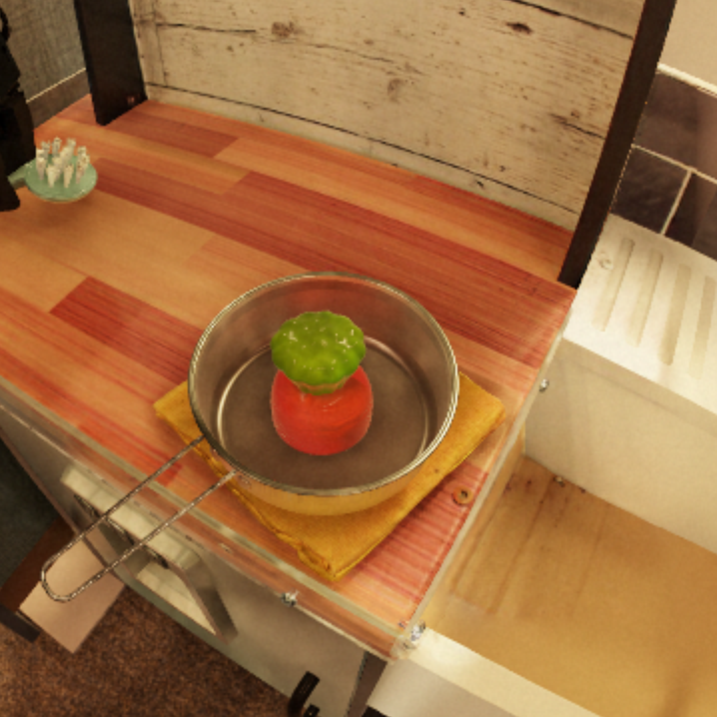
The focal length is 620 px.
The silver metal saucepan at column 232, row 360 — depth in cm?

24.4

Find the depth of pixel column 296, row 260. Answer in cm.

30.6

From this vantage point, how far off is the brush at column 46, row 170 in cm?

28.1

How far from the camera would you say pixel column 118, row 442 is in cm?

23.5

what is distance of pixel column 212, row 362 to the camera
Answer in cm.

23.0

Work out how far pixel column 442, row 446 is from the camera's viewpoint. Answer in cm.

22.9

